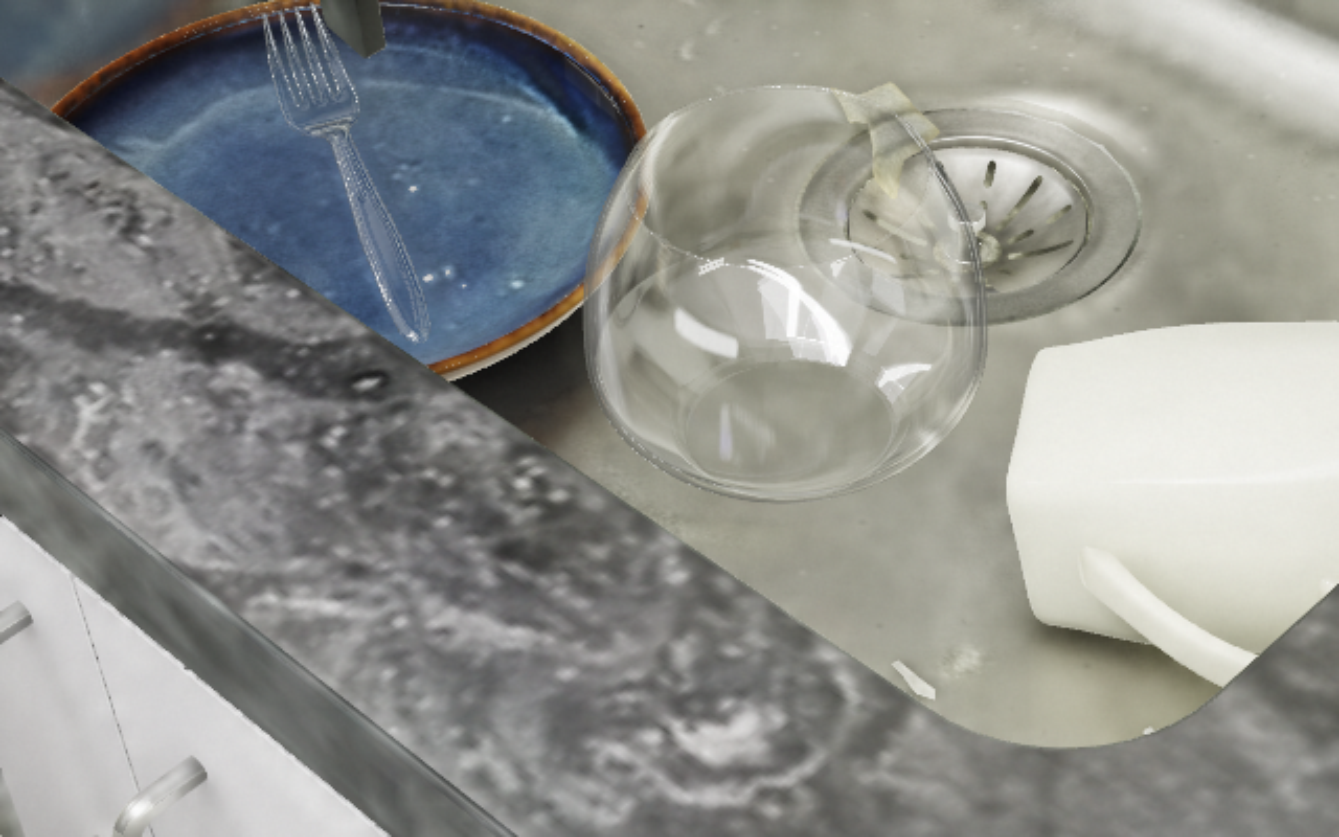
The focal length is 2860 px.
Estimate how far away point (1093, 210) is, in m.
0.960
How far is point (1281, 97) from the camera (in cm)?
97.4
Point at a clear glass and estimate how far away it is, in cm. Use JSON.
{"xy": [814, 231], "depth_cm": 90.7}
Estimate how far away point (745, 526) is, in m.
0.855
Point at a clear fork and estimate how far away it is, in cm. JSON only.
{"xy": [386, 258], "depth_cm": 92.3}
